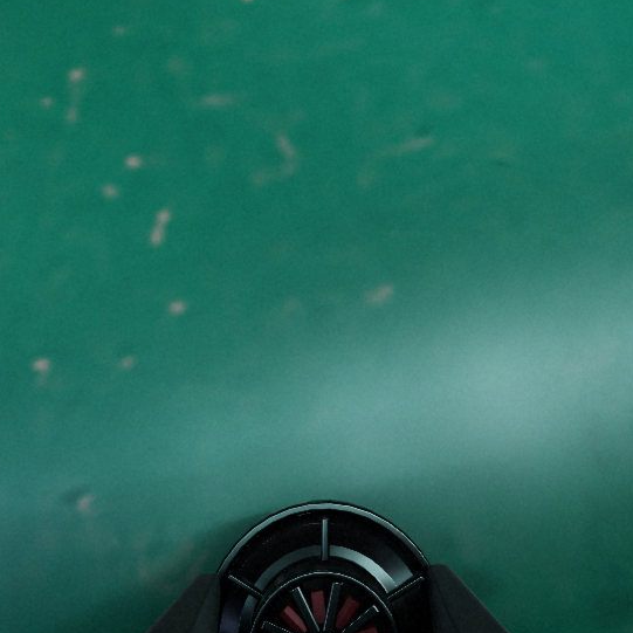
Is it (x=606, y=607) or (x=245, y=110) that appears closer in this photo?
(x=606, y=607)

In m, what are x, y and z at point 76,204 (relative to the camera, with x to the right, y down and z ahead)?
(-0.060, -0.028, 0.155)

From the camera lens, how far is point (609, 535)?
0.447 ft

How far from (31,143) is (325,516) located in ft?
0.400

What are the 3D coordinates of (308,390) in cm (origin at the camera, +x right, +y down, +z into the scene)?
(-0.2, 1.7, 14.4)

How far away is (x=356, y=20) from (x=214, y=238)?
0.071 metres

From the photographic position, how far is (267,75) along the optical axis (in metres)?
0.162

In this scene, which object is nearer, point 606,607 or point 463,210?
point 606,607

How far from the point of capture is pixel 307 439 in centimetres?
14.2

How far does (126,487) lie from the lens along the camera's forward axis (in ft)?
0.460

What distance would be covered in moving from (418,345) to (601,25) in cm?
10.0

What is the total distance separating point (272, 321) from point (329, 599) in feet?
0.236

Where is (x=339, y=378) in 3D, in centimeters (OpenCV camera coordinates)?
(0.5, 1.4, 14.5)

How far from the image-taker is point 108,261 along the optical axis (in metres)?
0.152

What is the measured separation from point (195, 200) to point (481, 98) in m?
0.077

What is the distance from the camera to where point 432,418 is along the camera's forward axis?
0.467ft

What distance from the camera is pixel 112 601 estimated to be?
135 mm

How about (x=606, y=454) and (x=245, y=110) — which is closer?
(x=606, y=454)

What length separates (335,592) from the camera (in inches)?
3.50

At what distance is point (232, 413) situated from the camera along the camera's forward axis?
0.143m

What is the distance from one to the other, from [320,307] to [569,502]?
70 millimetres
